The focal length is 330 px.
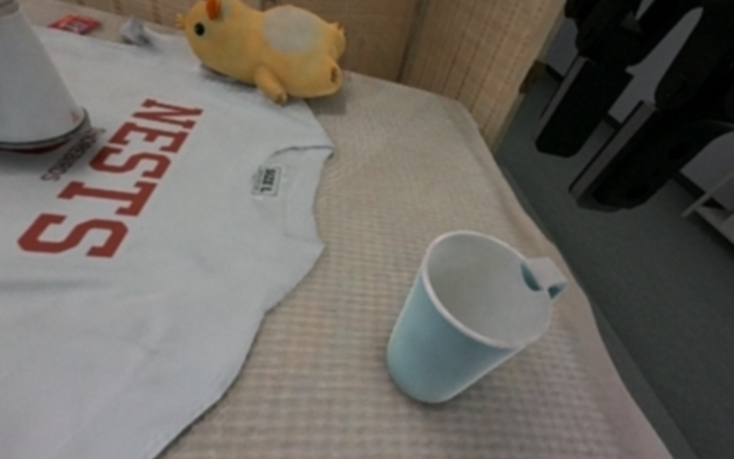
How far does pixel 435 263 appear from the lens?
218 millimetres

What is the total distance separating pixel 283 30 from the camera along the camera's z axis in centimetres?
44.3

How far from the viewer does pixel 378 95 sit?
23.31 inches

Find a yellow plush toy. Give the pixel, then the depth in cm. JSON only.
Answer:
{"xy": [311, 45], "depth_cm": 45.3}

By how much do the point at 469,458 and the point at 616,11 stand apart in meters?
0.250

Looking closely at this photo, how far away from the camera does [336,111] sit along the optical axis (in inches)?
20.26

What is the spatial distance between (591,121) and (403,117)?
446 millimetres

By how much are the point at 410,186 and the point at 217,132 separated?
235 mm

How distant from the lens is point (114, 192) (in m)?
0.308

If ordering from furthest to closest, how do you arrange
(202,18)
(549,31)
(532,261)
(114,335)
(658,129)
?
1. (549,31)
2. (202,18)
3. (114,335)
4. (532,261)
5. (658,129)

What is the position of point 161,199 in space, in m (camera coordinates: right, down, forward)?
(-0.177, -0.026, 0.313)

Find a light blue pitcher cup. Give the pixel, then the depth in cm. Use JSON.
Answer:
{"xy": [490, 297], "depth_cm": 22.9}

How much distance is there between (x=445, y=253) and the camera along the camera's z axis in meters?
0.215

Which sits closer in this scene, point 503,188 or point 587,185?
point 587,185

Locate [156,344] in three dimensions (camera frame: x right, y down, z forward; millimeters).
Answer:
(-132, 74, 226)

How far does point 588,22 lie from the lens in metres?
0.116

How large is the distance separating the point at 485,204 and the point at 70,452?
1.386ft

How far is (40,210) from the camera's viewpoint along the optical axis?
0.280 meters

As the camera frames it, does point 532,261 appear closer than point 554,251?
Yes
